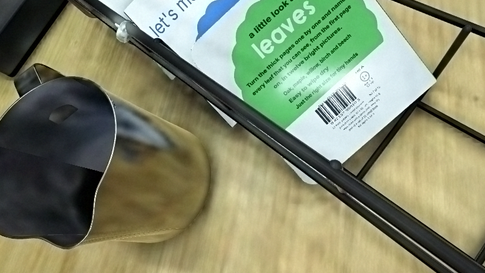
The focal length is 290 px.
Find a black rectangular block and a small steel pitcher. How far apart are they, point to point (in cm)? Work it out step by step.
Black rectangular block: at (0, 39), depth ≈ 24.6 cm
Small steel pitcher: at (75, 142), depth ≈ 17.0 cm
Gap in the image plane ≈ 14.3 cm
Depth gap = 24.6 - 17.0 = 7.6 cm
Straight-line distance = √(gap in the image plane² + depth gap²) = √(14.3² + 7.6²) = 16.2 cm
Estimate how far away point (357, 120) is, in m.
0.154
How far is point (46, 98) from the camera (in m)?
0.139
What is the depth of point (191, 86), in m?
0.156
